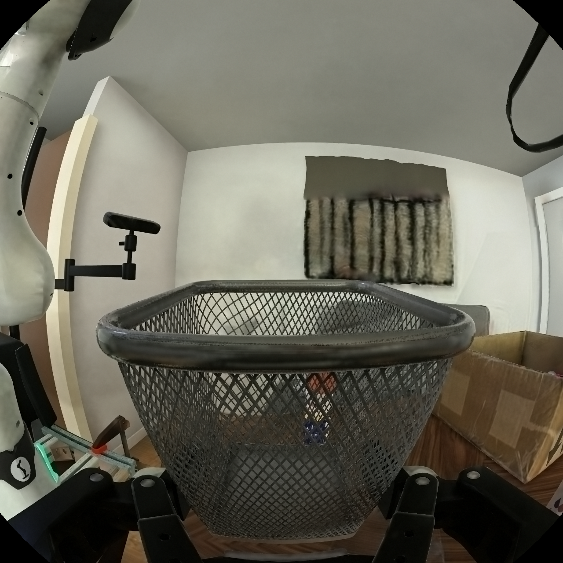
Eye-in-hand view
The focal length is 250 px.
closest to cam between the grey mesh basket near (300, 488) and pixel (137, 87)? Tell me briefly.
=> The grey mesh basket near (300, 488) is the nearer one.
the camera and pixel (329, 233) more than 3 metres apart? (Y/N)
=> N.
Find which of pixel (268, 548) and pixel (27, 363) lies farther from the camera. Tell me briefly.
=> Looks like pixel (27, 363).
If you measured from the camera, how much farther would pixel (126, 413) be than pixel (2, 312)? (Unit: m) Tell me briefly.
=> Around 1.187 metres, I think.
